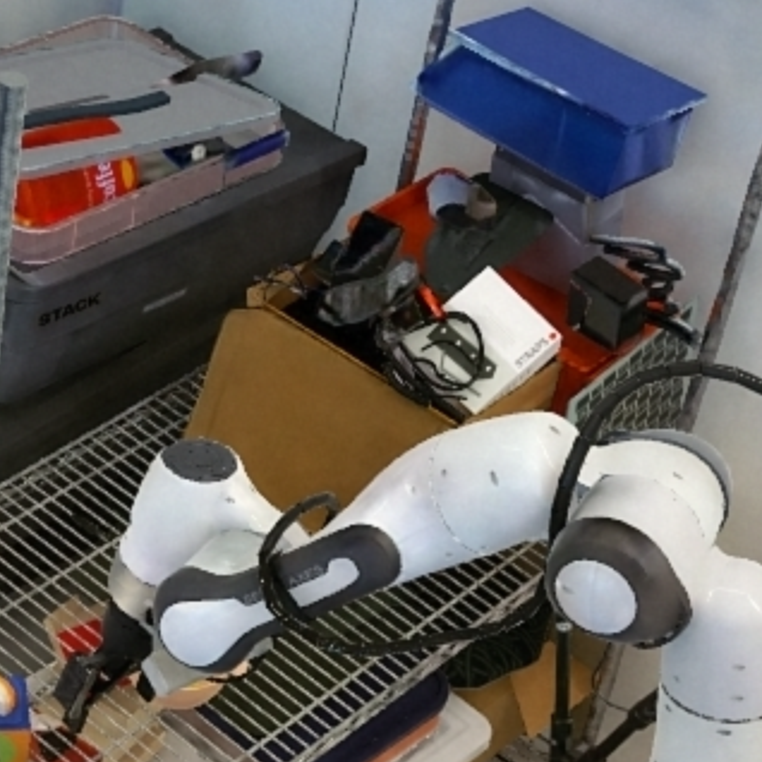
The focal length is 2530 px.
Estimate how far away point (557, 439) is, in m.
2.082
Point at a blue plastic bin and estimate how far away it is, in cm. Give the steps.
Position in the image: (528, 111)
Edge pixels: (448, 45), (673, 158)
Size in pixels = √((673 − 448)² + (158 − 45)²) = 252 px
Real size ≈ 31.4 cm
Depth = focal length × real size ÷ size in pixels = 2530 × 31.4 ÷ 252 = 315.2 cm
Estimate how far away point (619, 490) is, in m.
2.053
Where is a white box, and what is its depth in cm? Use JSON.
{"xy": [528, 339], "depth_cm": 304.9}
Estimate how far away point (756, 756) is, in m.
2.087
